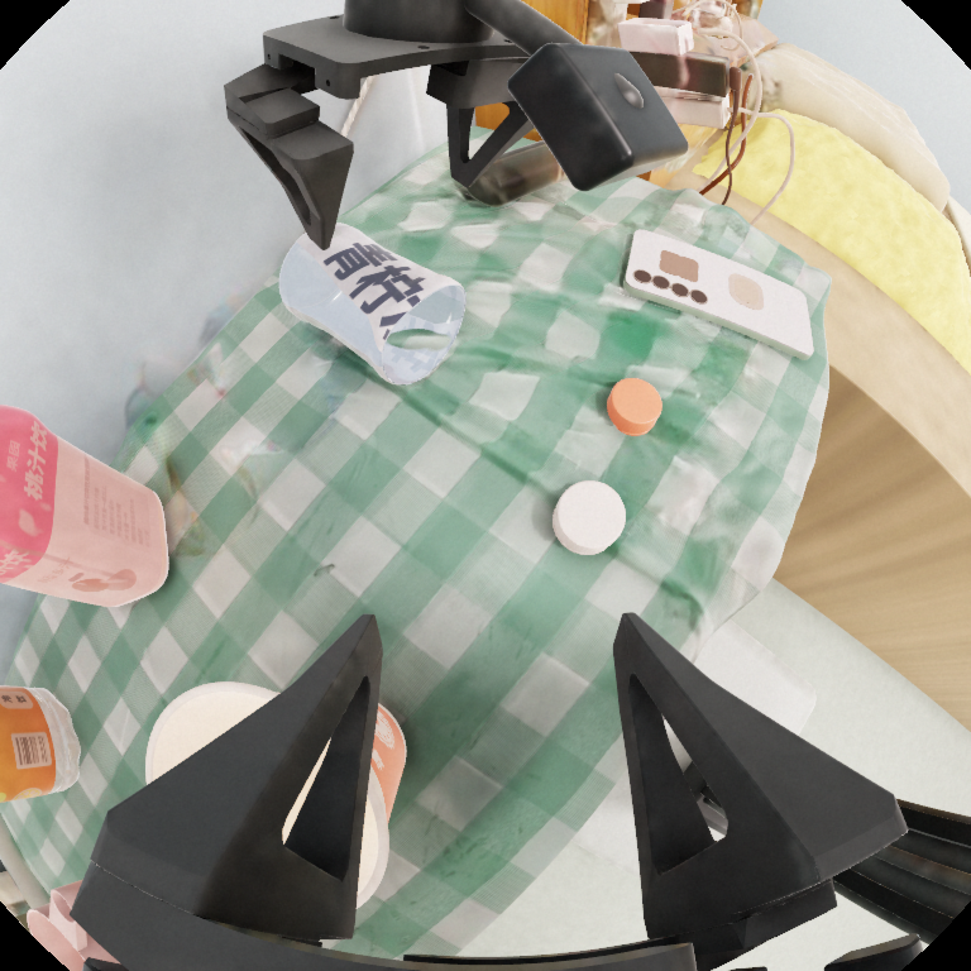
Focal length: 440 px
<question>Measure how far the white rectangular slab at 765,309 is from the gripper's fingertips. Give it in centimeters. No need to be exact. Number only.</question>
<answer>33</answer>
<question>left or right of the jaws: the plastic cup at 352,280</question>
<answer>left</answer>
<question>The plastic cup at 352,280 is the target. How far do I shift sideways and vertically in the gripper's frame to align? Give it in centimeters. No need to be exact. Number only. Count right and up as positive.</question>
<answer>-8, +7</answer>
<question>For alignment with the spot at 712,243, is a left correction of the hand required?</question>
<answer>Nope</answer>
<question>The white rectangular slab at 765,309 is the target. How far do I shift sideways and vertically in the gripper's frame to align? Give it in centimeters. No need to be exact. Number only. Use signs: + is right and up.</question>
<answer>+22, +6</answer>
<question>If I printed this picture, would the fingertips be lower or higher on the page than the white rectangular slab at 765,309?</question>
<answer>Lower</answer>
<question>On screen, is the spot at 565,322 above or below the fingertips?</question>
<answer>Above</answer>
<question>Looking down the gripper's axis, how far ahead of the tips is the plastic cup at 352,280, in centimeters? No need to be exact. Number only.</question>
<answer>17</answer>
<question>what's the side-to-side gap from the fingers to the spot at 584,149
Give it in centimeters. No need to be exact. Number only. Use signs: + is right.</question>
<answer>+2</answer>
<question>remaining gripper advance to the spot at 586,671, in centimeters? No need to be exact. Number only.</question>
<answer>6</answer>
